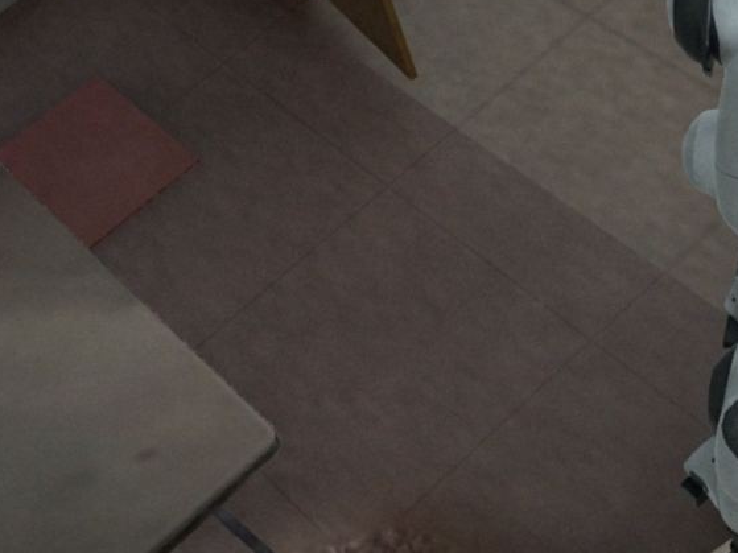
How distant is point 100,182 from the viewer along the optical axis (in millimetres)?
3004

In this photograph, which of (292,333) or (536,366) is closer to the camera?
(536,366)

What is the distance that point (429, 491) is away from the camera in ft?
7.65

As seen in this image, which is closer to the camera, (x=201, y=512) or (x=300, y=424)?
(x=201, y=512)

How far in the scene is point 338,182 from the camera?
9.268 ft

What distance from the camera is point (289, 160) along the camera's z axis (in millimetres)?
2901

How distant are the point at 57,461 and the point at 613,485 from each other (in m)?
1.01

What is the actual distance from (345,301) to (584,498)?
663 mm

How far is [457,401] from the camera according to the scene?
2426mm

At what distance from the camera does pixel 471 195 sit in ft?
8.88

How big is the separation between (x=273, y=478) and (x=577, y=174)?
33.95 inches

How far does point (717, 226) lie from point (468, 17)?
32.91 inches

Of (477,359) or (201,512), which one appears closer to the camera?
(201,512)

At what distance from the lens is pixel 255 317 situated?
2.67m

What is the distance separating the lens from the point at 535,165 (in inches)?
106.58

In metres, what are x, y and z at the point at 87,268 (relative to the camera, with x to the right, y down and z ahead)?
(-0.379, -0.009, 1.826)

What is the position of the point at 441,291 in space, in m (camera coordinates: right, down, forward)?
(0.142, 0.028, 2.585)

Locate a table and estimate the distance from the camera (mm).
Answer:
(38,512), 1611 mm
